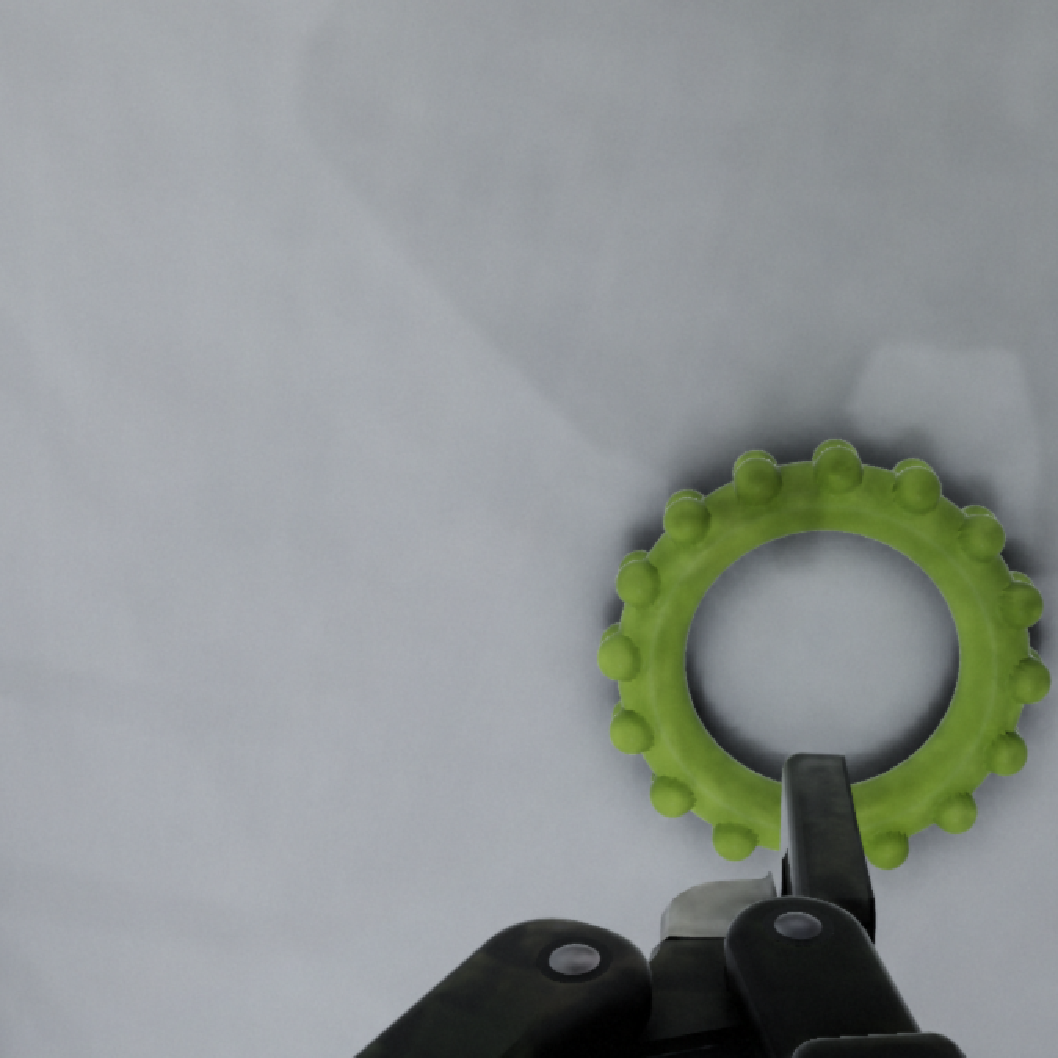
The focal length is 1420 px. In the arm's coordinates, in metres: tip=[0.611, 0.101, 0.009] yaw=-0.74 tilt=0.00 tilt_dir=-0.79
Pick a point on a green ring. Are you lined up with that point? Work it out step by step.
Green ring: pixel (1016, 681)
Spot straight below the gripper: (907, 649)
Error right in the image ≈ 0.014 m
Error up in the image ≈ -0.001 m
Image right, in the arm's axes = (cos(yaw), sin(yaw)) = (cos(-0.74), sin(-0.74)) = (0.738, -0.674)
Image up, in the arm's axes = (-sin(yaw), cos(yaw)) = (0.674, 0.738)
Move = error right * image right + error up * image up = 0.014 * (0.738, -0.674) + (-0.001) * (0.674, 0.738) = (0.010, -0.010) m
New position = tip + move = (0.611, 0.101) + (0.010, -0.010) = (0.621, 0.091) m
Distance to move = sqrt(0.010^2 + (-0.010)^2) = 0.014 m
Lined up (within 0.02 m)? 0.014 < 0.02, so yes
